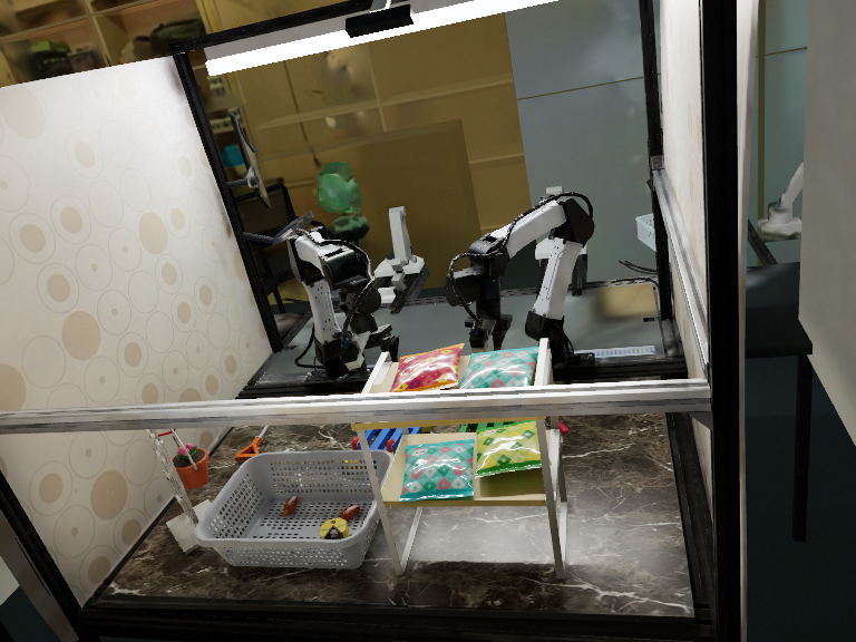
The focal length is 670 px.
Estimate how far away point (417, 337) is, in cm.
206.8
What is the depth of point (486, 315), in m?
1.536
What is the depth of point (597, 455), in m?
1.389
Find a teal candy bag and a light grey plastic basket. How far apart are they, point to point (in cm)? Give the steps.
Teal candy bag: at (447, 469), depth ≈ 113.9 cm
Light grey plastic basket: at (344, 547), depth ≈ 115.3 cm
Offset in the image plane ≈ 22.5 cm
Depth offset = 115.3 - 113.9 = 1.4 cm
Straight-line distance = √(offset in the image plane² + depth offset²) = √(22.5² + 1.4²) = 22.5 cm
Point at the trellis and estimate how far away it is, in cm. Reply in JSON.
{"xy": [182, 533], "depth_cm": 141.7}
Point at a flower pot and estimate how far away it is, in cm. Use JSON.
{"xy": [191, 467], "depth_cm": 136.0}
